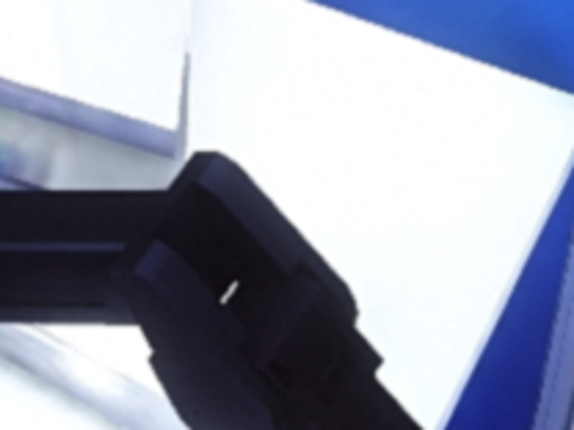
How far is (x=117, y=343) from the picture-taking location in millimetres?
2749

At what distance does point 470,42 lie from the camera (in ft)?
9.668

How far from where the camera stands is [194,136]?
290.2 cm

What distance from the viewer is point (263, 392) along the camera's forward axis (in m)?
2.394

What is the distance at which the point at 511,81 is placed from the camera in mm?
2948

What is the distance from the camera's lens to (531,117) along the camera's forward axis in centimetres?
293.2

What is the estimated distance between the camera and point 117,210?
7.958 ft

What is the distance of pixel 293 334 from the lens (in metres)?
2.411

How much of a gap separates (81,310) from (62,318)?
1.6cm

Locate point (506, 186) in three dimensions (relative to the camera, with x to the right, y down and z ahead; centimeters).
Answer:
(12.3, -1.6, 289.9)

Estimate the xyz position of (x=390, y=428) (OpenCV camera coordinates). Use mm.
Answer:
(49, 101, 2440)

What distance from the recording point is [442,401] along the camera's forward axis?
279.9 cm

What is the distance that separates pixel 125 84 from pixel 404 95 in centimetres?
21.0

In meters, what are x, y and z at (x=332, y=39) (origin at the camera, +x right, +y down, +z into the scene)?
(0.026, -0.100, 2.957)

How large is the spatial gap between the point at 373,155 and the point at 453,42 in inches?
3.66
